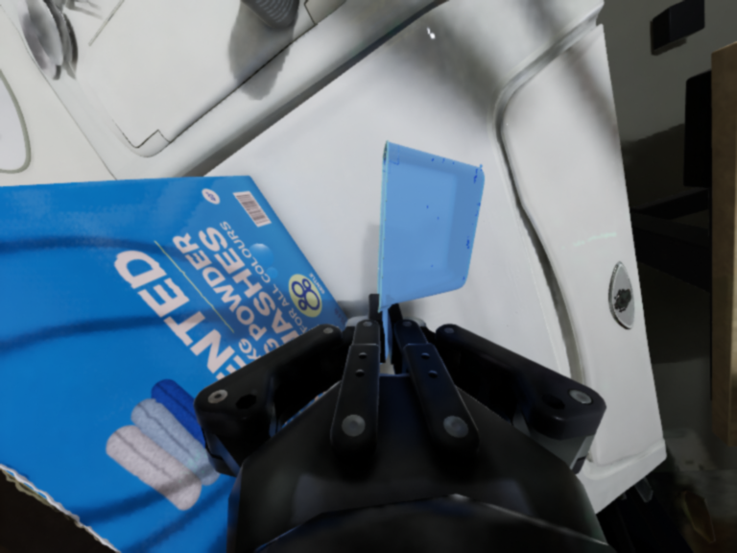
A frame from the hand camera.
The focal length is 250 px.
**Question:** Quick sanity check: the blue scoop at (443, 191) more than 0.2 m out from the camera?
**Answer:** No

**Question:** From the camera, how far is the large white panel at (568, 140) (m)? Tell me briefly.
**Answer:** About 0.241 m from the camera.

**Question:** How far into the scene is the spot at (193, 298), counting from the camera (m)? Answer in a sentence.
**Answer:** The depth is 0.166 m.

